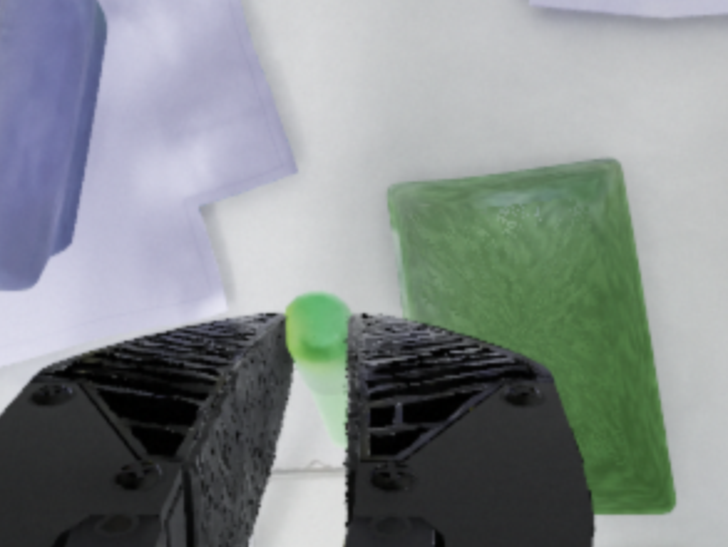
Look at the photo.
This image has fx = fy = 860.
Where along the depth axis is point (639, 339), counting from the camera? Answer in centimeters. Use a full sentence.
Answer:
The depth of point (639, 339) is 33.1 cm.
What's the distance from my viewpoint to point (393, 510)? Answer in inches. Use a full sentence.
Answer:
Measured from the camera, point (393, 510) is 3.3 in away.
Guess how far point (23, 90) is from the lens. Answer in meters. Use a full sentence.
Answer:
The camera is separated from point (23, 90) by 0.293 m.
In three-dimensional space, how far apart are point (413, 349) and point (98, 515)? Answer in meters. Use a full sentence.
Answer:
Taking depth into account, point (413, 349) and point (98, 515) are 0.054 m apart.
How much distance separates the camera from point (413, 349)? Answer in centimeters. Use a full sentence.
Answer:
Looking through the camera, point (413, 349) is about 12.5 cm away.
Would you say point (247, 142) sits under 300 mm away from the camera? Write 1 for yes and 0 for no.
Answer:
0
